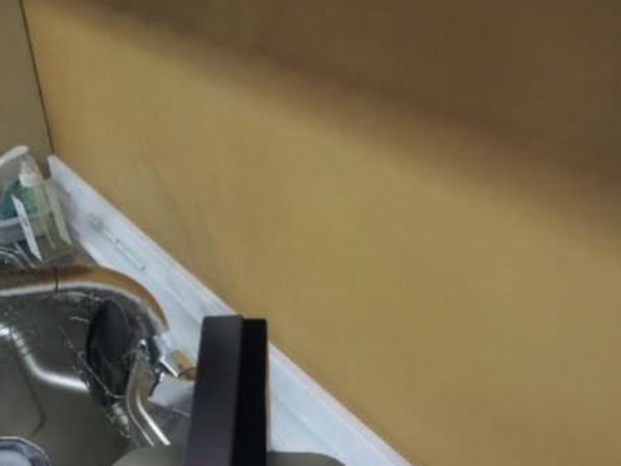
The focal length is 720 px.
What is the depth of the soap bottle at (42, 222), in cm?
130.6
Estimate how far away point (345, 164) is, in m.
0.666
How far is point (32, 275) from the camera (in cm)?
74.4
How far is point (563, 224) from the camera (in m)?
0.479
